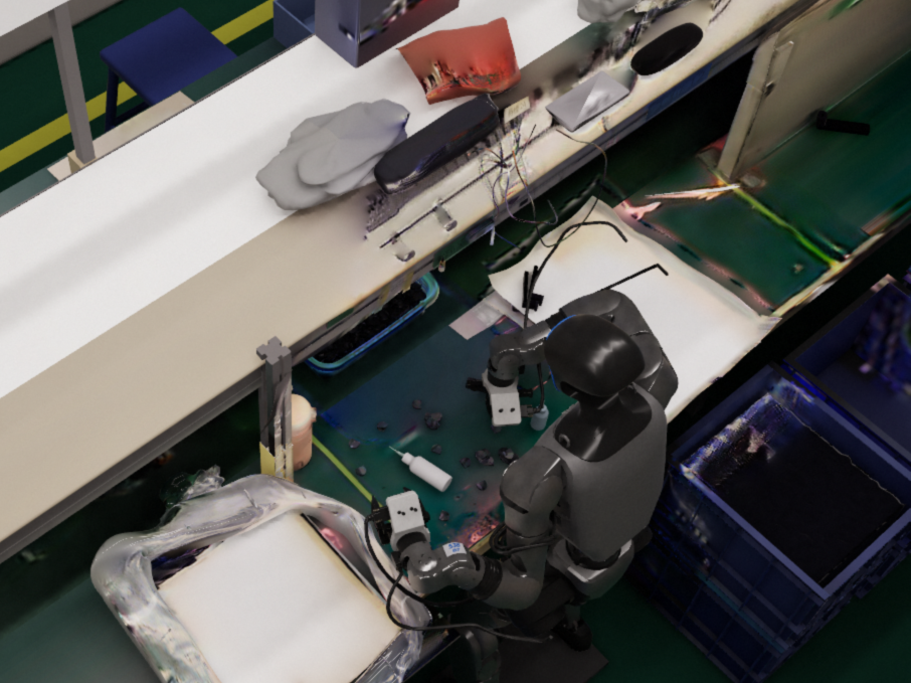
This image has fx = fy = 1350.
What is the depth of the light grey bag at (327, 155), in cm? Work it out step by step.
Real size: about 27.6 cm
Edges: (259, 183), (407, 123)
Apparent size = sqrt((407 - 259)^2 + (183 - 123)^2) = 160 px
Distance = focal length * real size / apparent size = 1350 * 27.6 / 160 = 232.9 cm
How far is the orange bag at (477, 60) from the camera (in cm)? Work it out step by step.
Real size: about 18.4 cm
Edges: (414, 73), (514, 53)
Apparent size = sqrt((514 - 414)^2 + (73 - 53)^2) = 102 px
Distance = focal length * real size / apparent size = 1350 * 18.4 / 102 = 243.5 cm
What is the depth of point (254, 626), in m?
2.217
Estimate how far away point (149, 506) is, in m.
2.412
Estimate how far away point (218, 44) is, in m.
3.495
